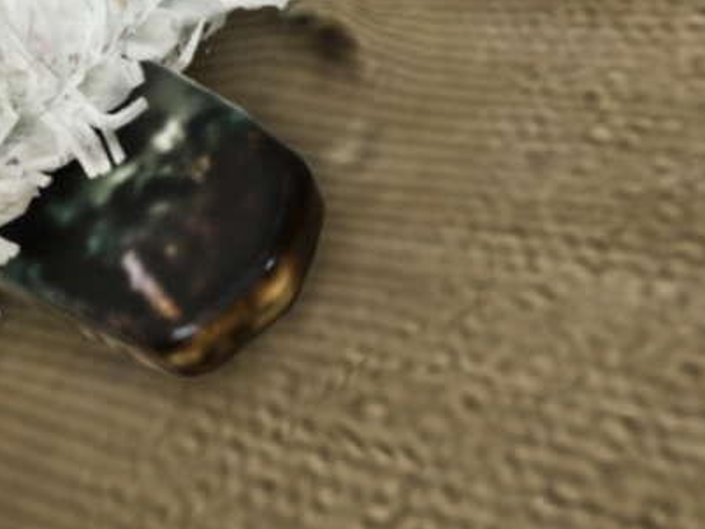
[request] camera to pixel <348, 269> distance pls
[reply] 16.8 centimeters
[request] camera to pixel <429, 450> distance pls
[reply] 14.2 centimeters
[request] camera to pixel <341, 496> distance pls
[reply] 14.2 centimeters
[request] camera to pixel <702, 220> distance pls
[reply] 15.1 centimeters
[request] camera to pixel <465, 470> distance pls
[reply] 13.9 centimeters
